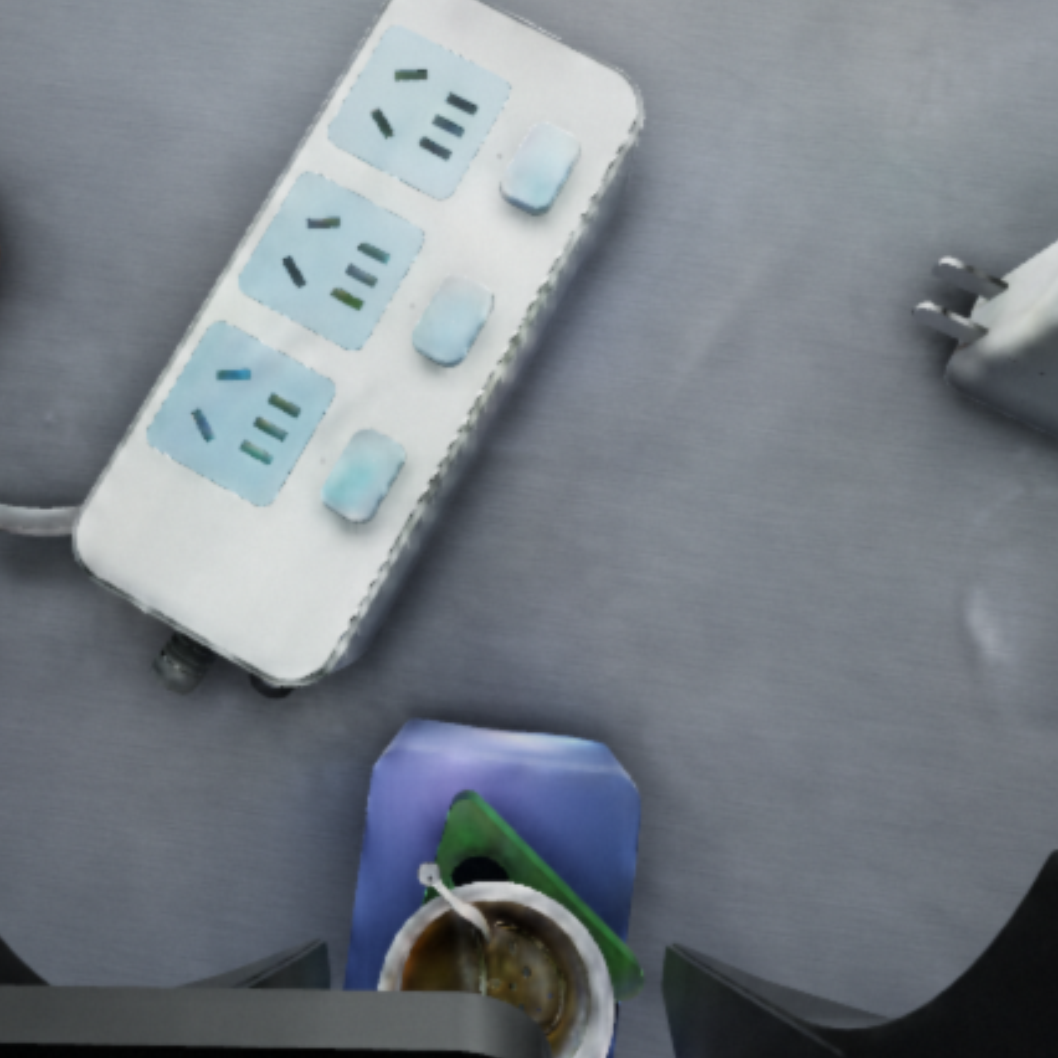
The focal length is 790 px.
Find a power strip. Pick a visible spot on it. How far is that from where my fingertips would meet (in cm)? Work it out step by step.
Where the fingertips would meet: at (495, 961), depth ≈ 14.9 cm
Power strip: at (294, 547), depth ≈ 18.0 cm
Forward = object depth - fingertip depth = 18.0 - 14.9 = 3.1 cm
Right of the fingertips ≈ -4.6 cm
Down from the fingertips ≈ -7.9 cm
Distance = √(forward² + right² + down²) = √(3.1² + (-4.6)² + (-7.9)²) = 9.7 cm
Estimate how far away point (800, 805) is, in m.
0.205
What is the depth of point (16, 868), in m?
0.207
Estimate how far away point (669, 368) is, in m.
0.215
